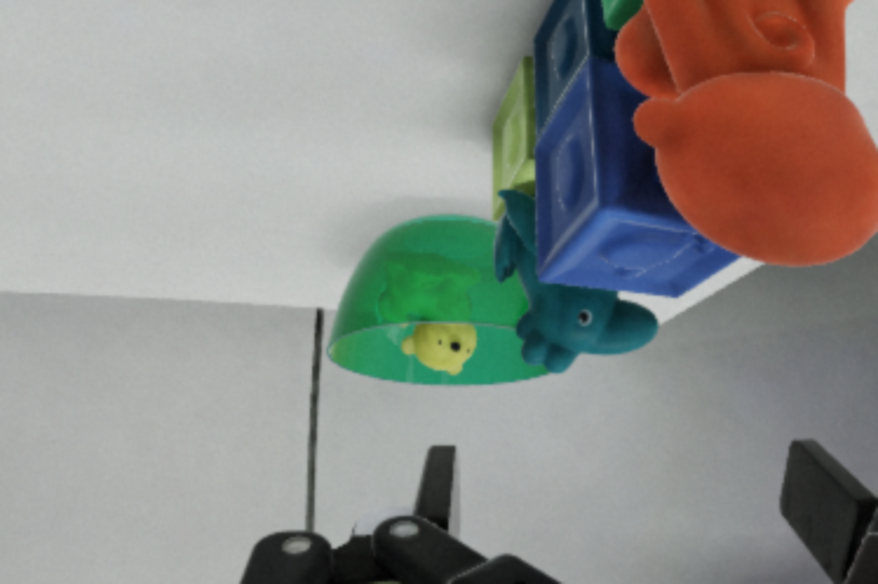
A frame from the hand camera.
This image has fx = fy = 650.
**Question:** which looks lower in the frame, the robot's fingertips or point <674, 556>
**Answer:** Point <674, 556>

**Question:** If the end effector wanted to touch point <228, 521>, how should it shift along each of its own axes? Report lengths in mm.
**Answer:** 252 mm to the left, 198 mm down and 289 mm forward

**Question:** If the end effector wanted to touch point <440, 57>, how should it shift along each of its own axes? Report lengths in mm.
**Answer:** 55 mm to the left, 122 mm up and 123 mm forward

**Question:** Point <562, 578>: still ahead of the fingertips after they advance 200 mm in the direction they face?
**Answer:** Yes

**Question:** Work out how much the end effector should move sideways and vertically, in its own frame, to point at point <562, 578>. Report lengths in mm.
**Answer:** 31 mm to the right and 277 mm down

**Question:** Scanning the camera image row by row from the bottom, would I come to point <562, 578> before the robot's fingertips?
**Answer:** Yes

